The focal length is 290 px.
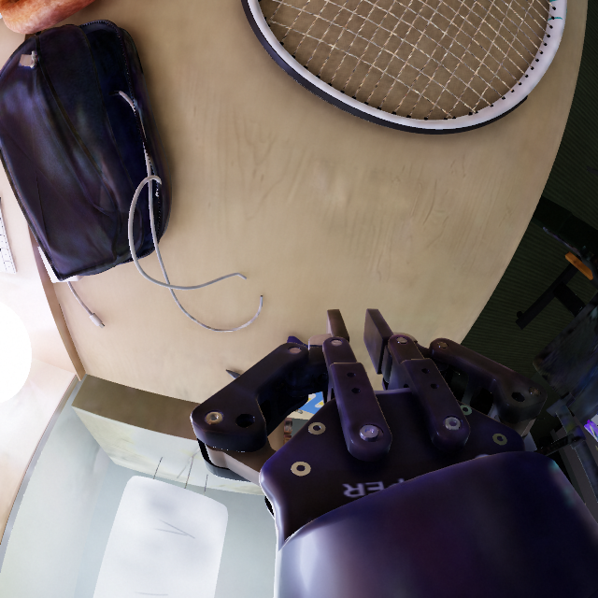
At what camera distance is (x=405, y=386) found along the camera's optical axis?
10.3 cm

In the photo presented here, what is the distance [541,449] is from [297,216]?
0.689 metres

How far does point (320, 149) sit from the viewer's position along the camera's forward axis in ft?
0.717

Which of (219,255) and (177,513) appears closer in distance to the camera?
(219,255)

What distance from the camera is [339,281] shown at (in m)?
0.294

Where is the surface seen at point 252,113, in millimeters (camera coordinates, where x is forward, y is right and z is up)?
(200, -37, 148)

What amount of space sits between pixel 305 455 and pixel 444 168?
9.97 inches

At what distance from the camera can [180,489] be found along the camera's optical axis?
1.678 ft

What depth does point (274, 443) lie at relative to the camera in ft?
2.062

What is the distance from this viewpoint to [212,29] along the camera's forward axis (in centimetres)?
15.4

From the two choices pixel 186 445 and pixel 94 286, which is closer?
pixel 94 286

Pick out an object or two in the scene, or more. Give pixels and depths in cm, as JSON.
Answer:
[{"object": "tennis racket", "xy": [506, 106], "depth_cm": 16.1}]

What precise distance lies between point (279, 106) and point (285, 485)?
240 mm

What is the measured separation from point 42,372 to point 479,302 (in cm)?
66.0

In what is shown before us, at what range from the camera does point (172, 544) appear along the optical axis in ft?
1.332

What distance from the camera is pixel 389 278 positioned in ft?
0.955

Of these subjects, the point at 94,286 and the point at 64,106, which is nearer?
the point at 64,106

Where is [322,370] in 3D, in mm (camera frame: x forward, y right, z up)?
(121, 10, -30)
